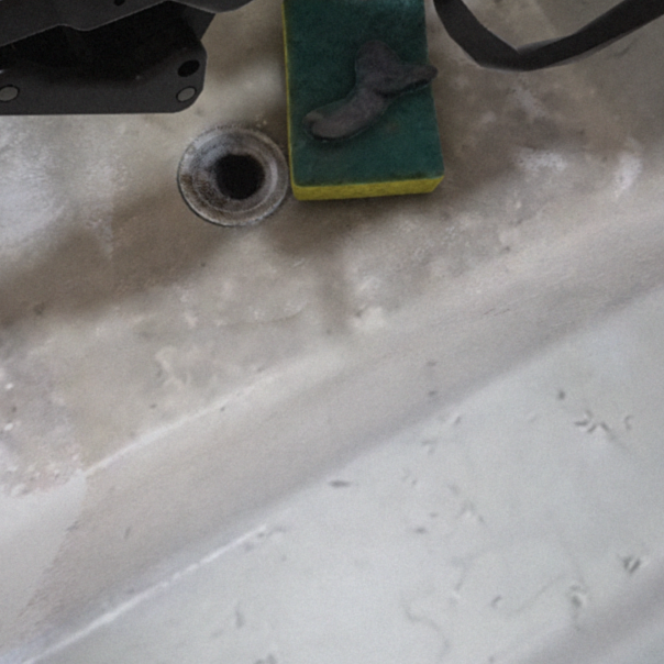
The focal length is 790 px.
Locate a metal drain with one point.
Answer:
(231, 162)

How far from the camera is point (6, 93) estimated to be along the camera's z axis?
0.544ft

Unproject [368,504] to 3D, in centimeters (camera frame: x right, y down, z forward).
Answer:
(1.3, 6.0, 27.6)

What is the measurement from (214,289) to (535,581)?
215 mm

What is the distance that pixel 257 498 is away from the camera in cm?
28.0

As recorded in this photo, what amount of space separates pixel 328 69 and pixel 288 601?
0.903 feet

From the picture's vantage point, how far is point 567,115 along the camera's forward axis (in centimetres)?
44.7

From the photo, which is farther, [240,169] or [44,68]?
[240,169]

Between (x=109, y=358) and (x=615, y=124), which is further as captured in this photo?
(x=615, y=124)

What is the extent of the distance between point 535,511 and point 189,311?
0.663 feet

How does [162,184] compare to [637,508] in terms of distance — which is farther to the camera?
[162,184]

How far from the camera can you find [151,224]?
41.3 cm

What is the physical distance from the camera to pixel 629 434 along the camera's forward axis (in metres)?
0.29

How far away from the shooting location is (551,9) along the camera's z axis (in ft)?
1.49

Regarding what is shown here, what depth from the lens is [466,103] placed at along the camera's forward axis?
0.45 m

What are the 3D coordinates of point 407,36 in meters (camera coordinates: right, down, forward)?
(0.040, -0.158, 0.426)

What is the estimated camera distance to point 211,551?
0.27 metres

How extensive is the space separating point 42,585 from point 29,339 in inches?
5.41
